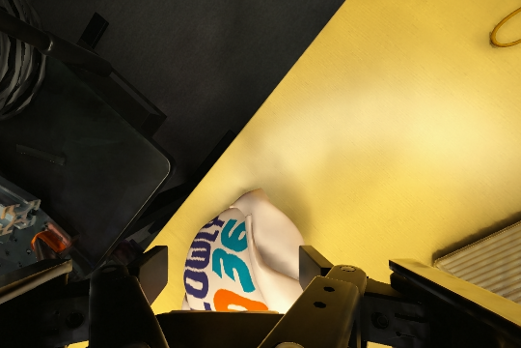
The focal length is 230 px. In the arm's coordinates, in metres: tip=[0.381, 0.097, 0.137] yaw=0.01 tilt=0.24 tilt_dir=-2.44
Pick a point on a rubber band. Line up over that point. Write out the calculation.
Rubber band: at (500, 24)
Spot straight below the gripper: (247, 228)
Error right in the image ≈ 0.208 m
Error up in the image ≈ 0.169 m
Image right, in the arm's axes = (cos(yaw), sin(yaw)) = (cos(0.01), sin(0.01)) = (1.000, 0.010)
Image up, in the arm's axes = (-sin(yaw), cos(yaw)) = (-0.010, 1.000)
Move = error right × image right + error up × image up = 0.208 × (1.000, 0.010) + 0.169 × (-0.010, 1.000) = (0.206, 0.171) m
New position = tip + move = (0.381, 0.097) + (0.206, 0.171) = (0.587, 0.268) m
Length of the move = √(0.206² + 0.171²) = 0.268 m
Already lined up (within 0.02 m)? 0.268 ≥ 0.02, so no
